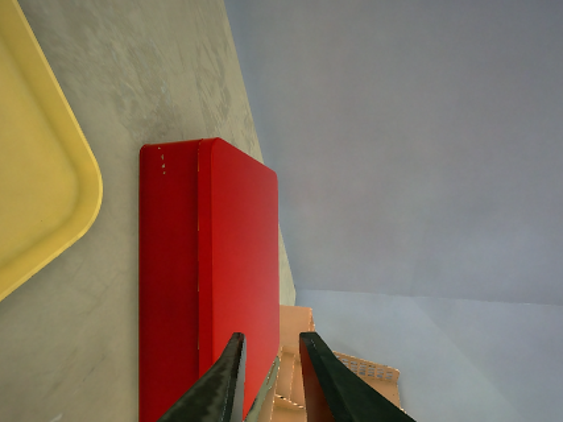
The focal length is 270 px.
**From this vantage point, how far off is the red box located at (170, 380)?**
That's 201 mm.

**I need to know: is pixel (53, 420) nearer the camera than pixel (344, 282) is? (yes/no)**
Yes

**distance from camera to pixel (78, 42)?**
It's roughly 162 mm from the lens.

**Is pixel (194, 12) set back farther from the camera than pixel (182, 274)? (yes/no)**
Yes

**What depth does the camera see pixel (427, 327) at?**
That's 810 mm.

